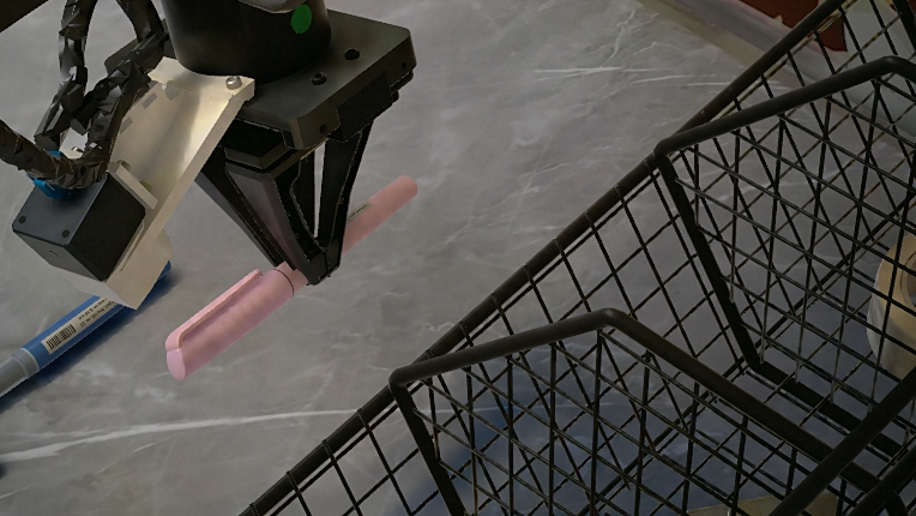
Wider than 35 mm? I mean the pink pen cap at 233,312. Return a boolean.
False
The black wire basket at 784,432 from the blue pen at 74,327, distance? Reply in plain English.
Straight-line distance, the black wire basket at 784,432 to the blue pen at 74,327: 577 mm.
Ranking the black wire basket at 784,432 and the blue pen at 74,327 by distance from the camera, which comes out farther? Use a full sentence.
Measured from the camera, the farther of the black wire basket at 784,432 and the blue pen at 74,327 is the blue pen.
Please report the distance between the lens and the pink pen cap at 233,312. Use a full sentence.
The picture puts the pink pen cap at 233,312 at a depth of 1009 mm.
